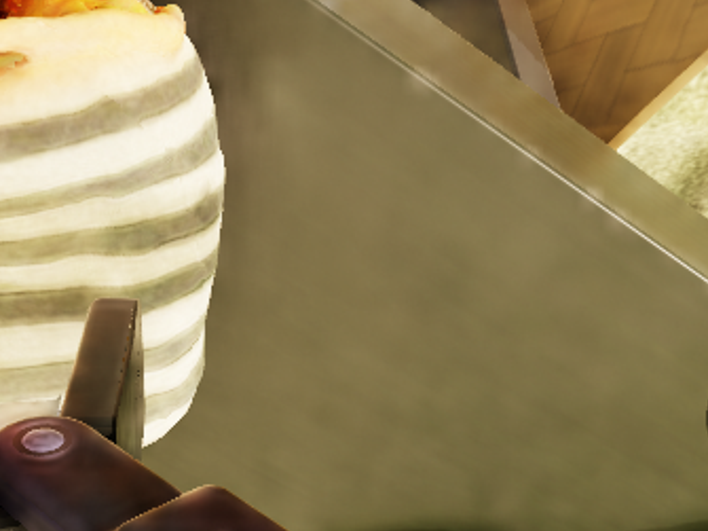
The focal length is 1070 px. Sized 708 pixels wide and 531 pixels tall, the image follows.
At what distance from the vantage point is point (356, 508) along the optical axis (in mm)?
303

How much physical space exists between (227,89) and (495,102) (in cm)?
6.0

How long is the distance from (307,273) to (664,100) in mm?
104

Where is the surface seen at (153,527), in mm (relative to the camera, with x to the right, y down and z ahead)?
(-17, 22, 89)

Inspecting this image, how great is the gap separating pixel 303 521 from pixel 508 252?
0.108 metres

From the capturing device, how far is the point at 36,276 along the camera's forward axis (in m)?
0.186

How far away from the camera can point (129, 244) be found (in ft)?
0.610

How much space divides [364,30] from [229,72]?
0.029 metres

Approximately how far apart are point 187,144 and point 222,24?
3.5 cm

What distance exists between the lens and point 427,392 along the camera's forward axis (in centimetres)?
27.5

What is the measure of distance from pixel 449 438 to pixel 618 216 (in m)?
0.079

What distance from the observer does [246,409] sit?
0.278m

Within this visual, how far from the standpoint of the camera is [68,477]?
102 mm

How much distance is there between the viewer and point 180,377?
206 millimetres

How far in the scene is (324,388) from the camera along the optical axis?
0.898 ft

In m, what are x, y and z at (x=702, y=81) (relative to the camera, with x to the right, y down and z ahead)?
(0.111, -0.059, 0.351)

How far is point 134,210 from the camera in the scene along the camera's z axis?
0.184 metres

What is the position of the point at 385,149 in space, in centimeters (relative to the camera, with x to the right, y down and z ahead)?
(0.7, -2.5, 23.0)
